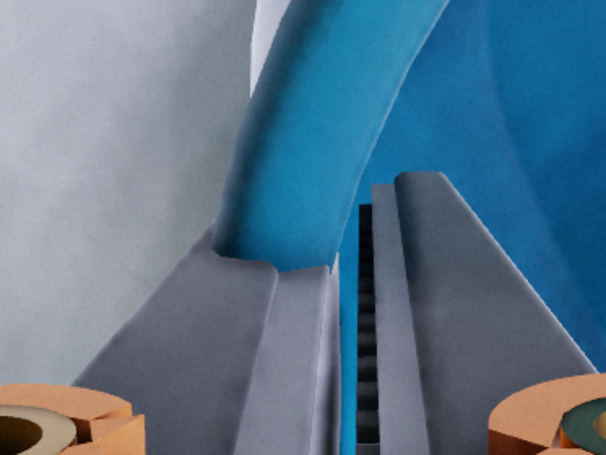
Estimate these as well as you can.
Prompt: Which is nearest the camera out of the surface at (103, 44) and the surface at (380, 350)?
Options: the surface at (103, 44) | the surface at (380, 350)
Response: the surface at (380, 350)

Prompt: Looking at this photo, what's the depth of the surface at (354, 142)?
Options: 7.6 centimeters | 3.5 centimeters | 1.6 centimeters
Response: 7.6 centimeters

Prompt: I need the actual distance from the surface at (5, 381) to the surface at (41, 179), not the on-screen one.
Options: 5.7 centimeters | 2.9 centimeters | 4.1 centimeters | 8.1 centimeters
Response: 4.1 centimeters

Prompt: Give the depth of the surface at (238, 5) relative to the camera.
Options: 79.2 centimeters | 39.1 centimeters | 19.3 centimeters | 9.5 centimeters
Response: 19.3 centimeters

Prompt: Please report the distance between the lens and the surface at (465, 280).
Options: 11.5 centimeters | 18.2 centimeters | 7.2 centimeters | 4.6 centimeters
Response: 7.2 centimeters

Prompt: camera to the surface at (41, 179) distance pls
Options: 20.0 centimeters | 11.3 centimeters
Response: 20.0 centimeters

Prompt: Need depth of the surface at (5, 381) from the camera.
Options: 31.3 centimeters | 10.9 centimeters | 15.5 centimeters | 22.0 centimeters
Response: 22.0 centimeters

